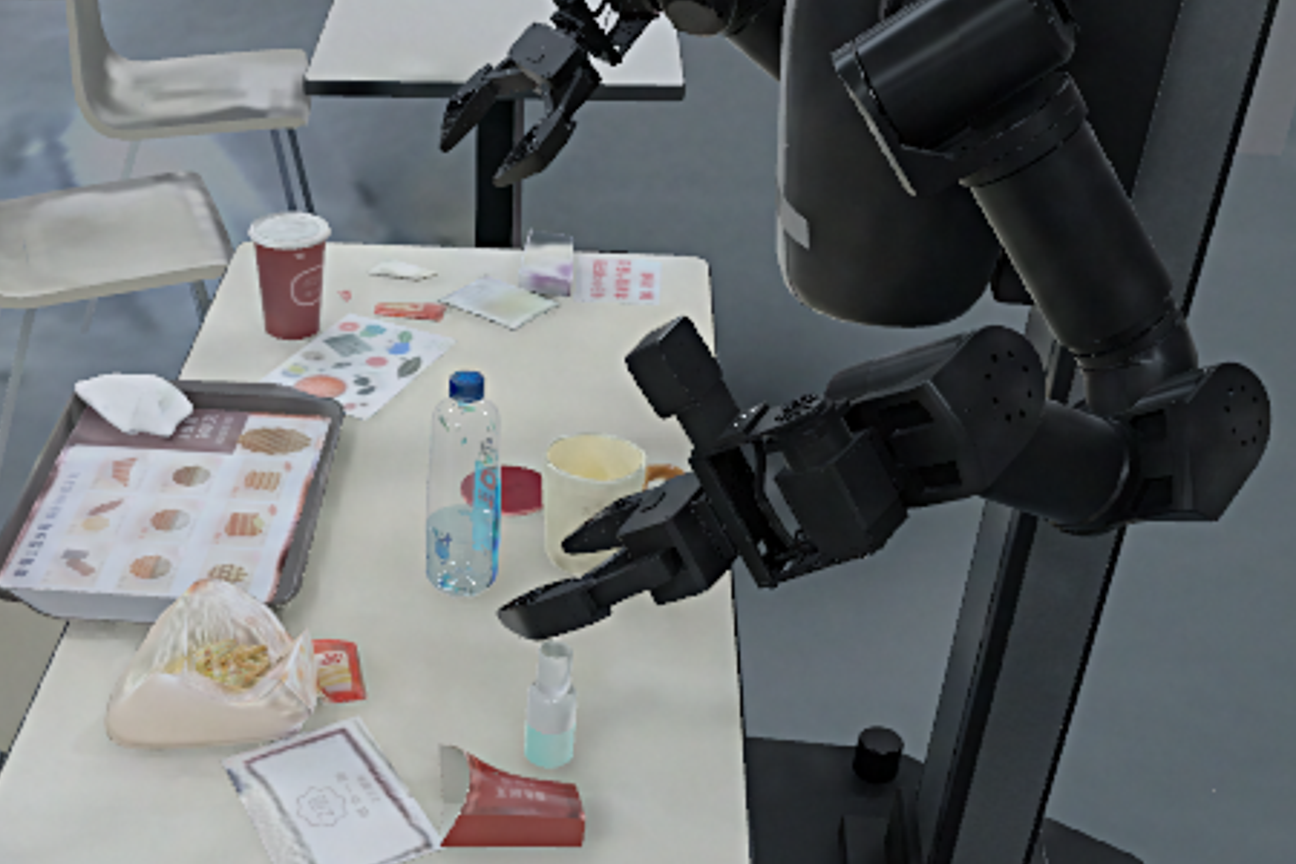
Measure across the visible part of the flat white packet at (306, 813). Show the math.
Real size ≈ 12.5 cm
Edges: (256, 831), (401, 780)
Size in the image = √((401 − 256)² + (831 − 780)²) = 154 px
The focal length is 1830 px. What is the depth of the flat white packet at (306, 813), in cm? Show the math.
Distance from the camera = focal length × real size / size in the image = 1830 × 12.5 / 154 = 148.5 cm
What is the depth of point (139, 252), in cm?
306.0
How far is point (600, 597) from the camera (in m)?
1.158
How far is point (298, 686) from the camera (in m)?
1.474
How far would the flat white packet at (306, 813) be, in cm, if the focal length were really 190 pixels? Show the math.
Distance from the camera = focal length × real size / size in the image = 190 × 12.5 / 154 = 15.4 cm
